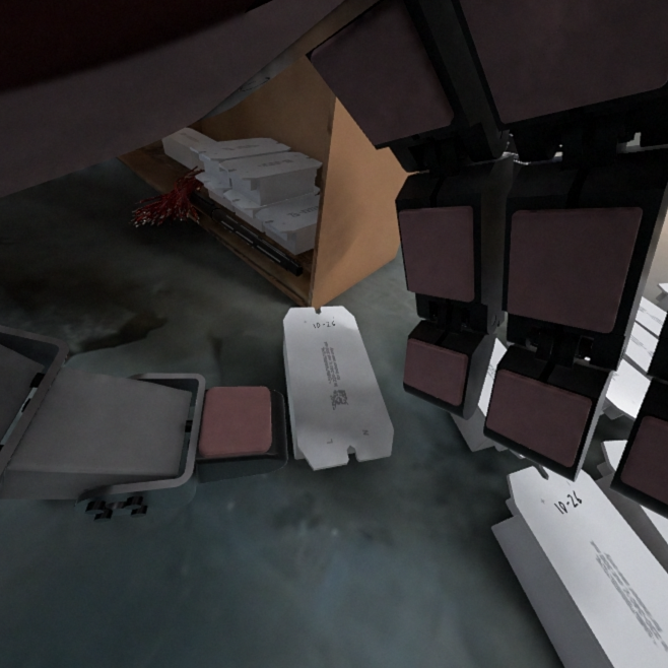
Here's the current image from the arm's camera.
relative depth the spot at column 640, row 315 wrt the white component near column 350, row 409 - 7.9 centimeters
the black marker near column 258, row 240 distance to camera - 22.2 centimeters
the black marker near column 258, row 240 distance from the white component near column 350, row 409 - 15.5 centimeters
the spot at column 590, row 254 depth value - 6.3 centimeters
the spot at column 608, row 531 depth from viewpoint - 10.7 centimeters
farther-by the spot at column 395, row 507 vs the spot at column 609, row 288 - 6.2 centimeters
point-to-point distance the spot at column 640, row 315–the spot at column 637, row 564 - 18.3 centimeters
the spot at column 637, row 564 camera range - 10.1 centimeters
